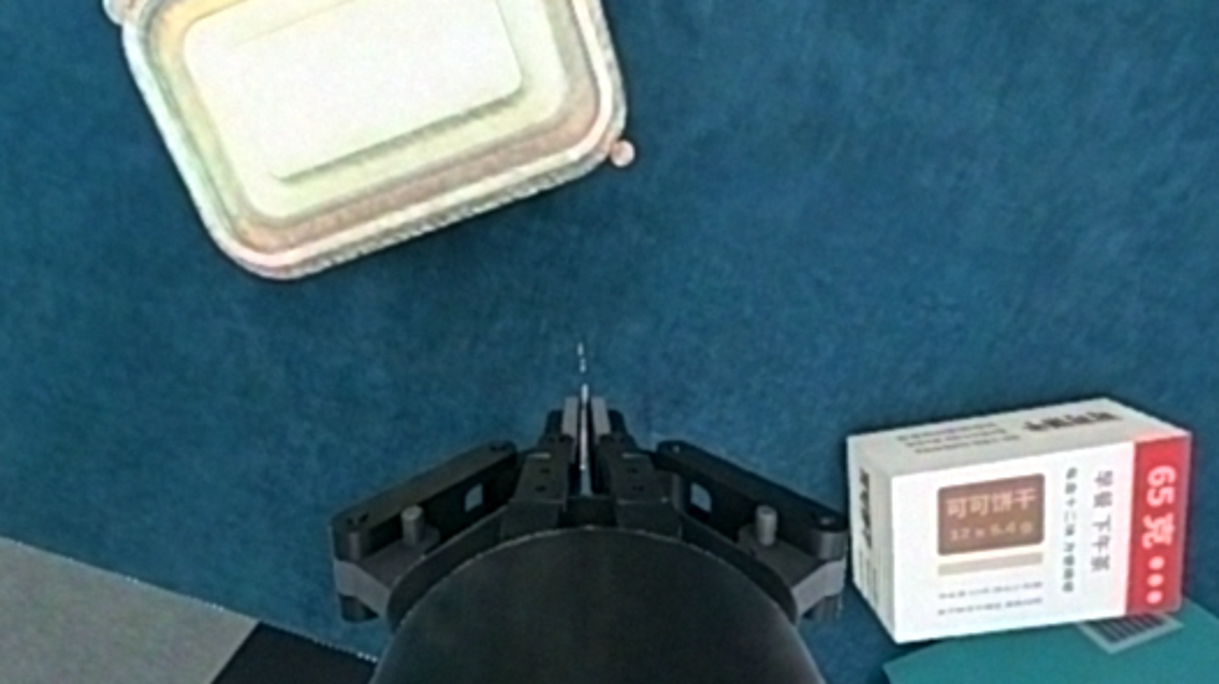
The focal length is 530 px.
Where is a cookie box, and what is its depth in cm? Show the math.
Location: (1034, 497)
Opposite edges: (1011, 413), (1036, 625)
Size in the image = √((1036 - 1011)² + (625 - 413)²) = 213 px
True size ≈ 11.1 cm
Distance from the camera = focal length × true size / size in the image = 530 × 11.1 / 213 = 27.6 cm
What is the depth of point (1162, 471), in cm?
26.6
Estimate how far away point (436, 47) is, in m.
0.207
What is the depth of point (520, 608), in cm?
6.7
